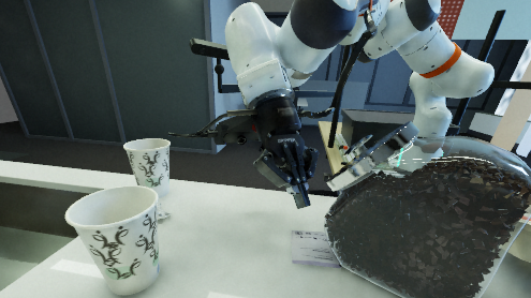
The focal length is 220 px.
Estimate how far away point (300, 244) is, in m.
0.358
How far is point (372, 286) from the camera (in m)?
0.294
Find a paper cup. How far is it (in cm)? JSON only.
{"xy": [157, 153], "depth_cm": 43.9}
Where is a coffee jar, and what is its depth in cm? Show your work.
Location: (433, 251)
Endpoints: (391, 291), (468, 137)
Span in pixels = sqrt((468 - 391)^2 + (291 - 137)^2) = 172 px
Physical span ≈ 19.8 cm
Depth = focal length * physical span / span in pixels = 220 * 19.8 / 172 = 25.3 cm
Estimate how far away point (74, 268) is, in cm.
30.5
